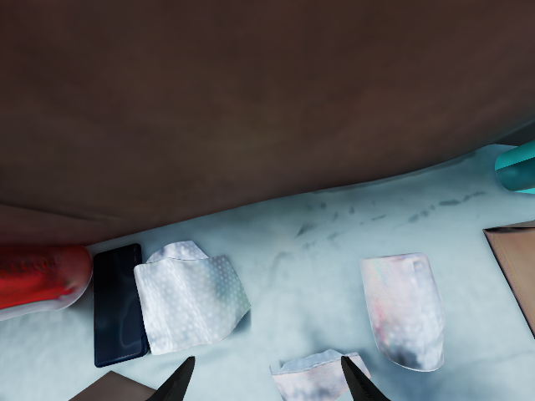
how much do we shift the wrist sideways to center the fingers on the red bottle at column 58, row 280
Left 28.3 cm.
Lateral offset, tool tip to the bubble wrap sheet at column 212, row 296?
Left 6.7 cm.
How far left/right must the TCP travel to sit in line with the black phone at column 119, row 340?
Left 21.0 cm.
Point column 28, row 377 — how much sideways and how much up or down to line up?
Left 34.9 cm / down 16.6 cm.
How far is point column 478, row 322 displaced sideways from the gripper fingers?
Right 28.1 cm.
